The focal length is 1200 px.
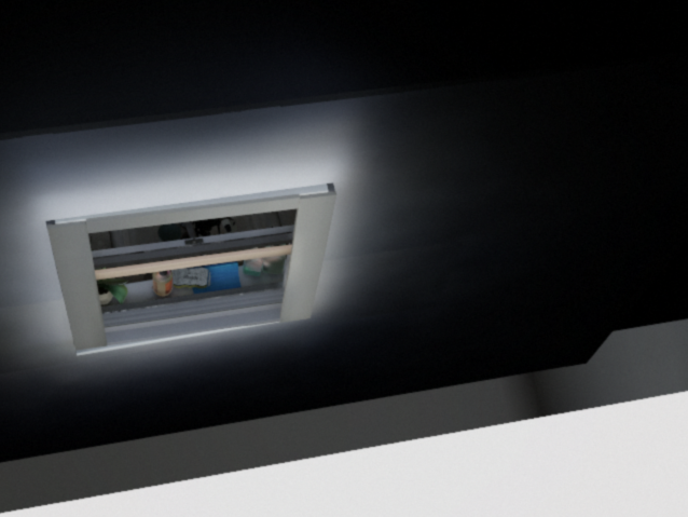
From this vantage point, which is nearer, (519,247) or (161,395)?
(519,247)

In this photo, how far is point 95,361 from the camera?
4.160m

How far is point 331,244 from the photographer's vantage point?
3.716 metres

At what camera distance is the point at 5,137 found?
280.7 cm

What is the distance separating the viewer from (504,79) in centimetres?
304.9

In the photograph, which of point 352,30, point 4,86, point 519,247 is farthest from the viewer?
point 519,247

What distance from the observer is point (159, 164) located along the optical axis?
3.065m

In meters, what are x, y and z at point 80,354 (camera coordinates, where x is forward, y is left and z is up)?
(3.954, 0.868, -0.316)

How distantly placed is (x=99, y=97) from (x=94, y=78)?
57 mm

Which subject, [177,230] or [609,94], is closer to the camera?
[609,94]

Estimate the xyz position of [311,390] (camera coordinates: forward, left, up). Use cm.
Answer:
(494.0, 13.5, -54.1)

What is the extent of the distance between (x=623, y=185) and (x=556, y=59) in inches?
33.10

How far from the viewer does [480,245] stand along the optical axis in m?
3.970

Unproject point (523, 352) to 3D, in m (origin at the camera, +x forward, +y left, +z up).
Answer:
(5.089, -0.761, -0.398)

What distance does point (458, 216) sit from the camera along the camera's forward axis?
373.0 centimetres

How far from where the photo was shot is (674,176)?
3.804 meters

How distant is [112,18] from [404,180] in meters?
0.957

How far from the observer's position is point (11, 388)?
4.218m

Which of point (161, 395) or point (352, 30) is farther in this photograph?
point (161, 395)

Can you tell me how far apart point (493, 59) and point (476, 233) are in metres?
0.938

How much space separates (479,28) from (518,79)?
16.5cm

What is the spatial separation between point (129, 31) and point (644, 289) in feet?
8.320

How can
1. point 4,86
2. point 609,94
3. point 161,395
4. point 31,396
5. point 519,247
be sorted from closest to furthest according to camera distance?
1. point 4,86
2. point 609,94
3. point 519,247
4. point 31,396
5. point 161,395
